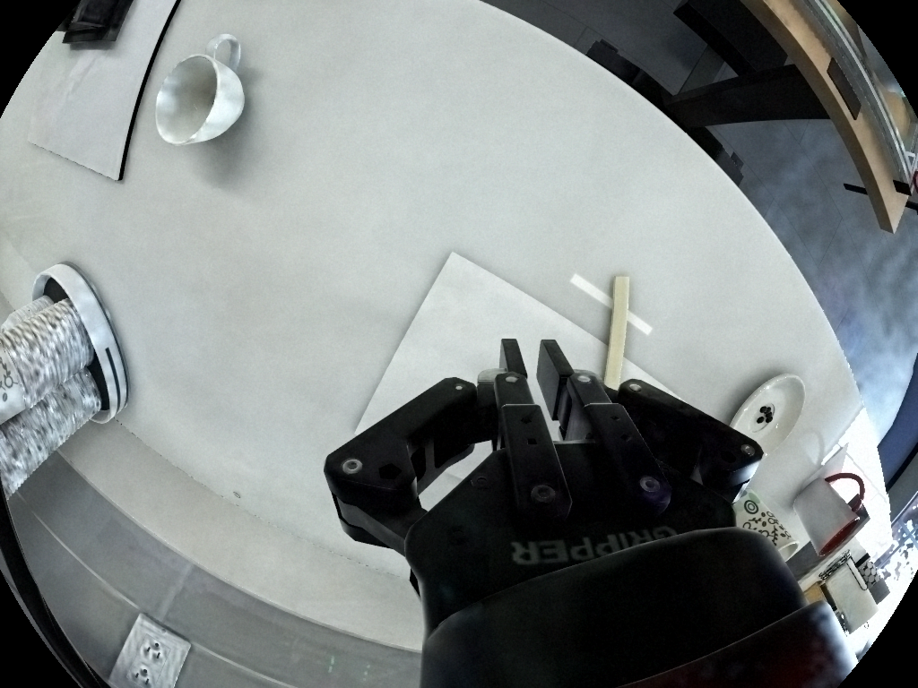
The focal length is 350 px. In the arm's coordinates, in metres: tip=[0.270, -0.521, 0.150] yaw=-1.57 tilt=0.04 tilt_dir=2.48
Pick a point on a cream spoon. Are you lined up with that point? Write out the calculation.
Cream spoon: at (610, 380)
Where the gripper would land: (511, 303)
Error right in the picture ~ 0.082 m
Error up in the picture ~ -0.055 m
Picture right, in the arm's axes = (cos(yaw), sin(yaw)) = (cos(-1.57), sin(-1.57)) = (0.001, -1.000)
Picture up, in the arm's axes = (-sin(yaw), cos(yaw)) = (1.000, 0.001)
Move = error right * picture right + error up * picture up = 0.082 * (0.001, -1.000) + (-0.055) * (1.000, 0.001) = (-0.055, -0.082) m
Target = tip + move = (0.270, -0.521) + (-0.055, -0.082) = (0.215, -0.603) m
Distance to move = sqrt((-0.055)**2 + (-0.082)**2) = 0.099 m
Lined up (within 0.02 m)? 0.099 >= 0.02, so no
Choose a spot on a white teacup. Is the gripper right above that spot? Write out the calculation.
White teacup: at (194, 84)
Where the gripper would land: (511, 303)
Error right in the picture ~ -0.229 m
Error up in the picture ~ 0.175 m
Picture right, in the arm's axes = (cos(yaw), sin(yaw)) = (cos(-1.57), sin(-1.57)) = (0.001, -1.000)
Picture up, in the arm's axes = (-sin(yaw), cos(yaw)) = (1.000, 0.001)
Move = error right * picture right + error up * picture up = -0.229 * (0.001, -1.000) + 0.175 * (1.000, 0.001) = (0.175, 0.229) m
Target = tip + move = (0.270, -0.521) + (0.175, 0.229) = (0.445, -0.292) m
Distance to move = sqrt(0.175**2 + 0.229**2) = 0.288 m
Lined up (within 0.02 m)? 0.288 >= 0.02, so no
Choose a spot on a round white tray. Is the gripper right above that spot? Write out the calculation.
Round white tray: at (101, 333)
Where the gripper would land: (511, 303)
Error right in the picture ~ -0.431 m
Error up in the picture ~ -0.027 m
Picture right, in the arm's axes = (cos(yaw), sin(yaw)) = (cos(-1.57), sin(-1.57)) = (0.001, -1.000)
Picture up, in the arm's axes = (-sin(yaw), cos(yaw)) = (1.000, 0.001)
Move = error right * picture right + error up * picture up = -0.431 * (0.001, -1.000) + (-0.027) * (1.000, 0.001) = (-0.027, 0.431) m
Target = tip + move = (0.270, -0.521) + (-0.027, 0.431) = (0.243, -0.090) m
Distance to move = sqrt((-0.027)**2 + 0.431**2) = 0.432 m
Lined up (within 0.02 m)? 0.432 >= 0.02, so no
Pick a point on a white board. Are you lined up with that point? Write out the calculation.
White board: at (110, 164)
Where the gripper would land: (511, 303)
Error right in the picture ~ -0.370 m
Error up in the picture ~ 0.144 m
Picture right, in the arm's axes = (cos(yaw), sin(yaw)) = (cos(-1.57), sin(-1.57)) = (0.001, -1.000)
Picture up, in the arm's axes = (-sin(yaw), cos(yaw)) = (1.000, 0.001)
Move = error right * picture right + error up * picture up = -0.370 * (0.001, -1.000) + 0.144 * (1.000, 0.001) = (0.144, 0.370) m
Target = tip + move = (0.270, -0.521) + (0.144, 0.370) = (0.414, -0.151) m
Distance to move = sqrt(0.144**2 + 0.370**2) = 0.397 m
Lined up (within 0.02 m)? 0.397 >= 0.02, so no
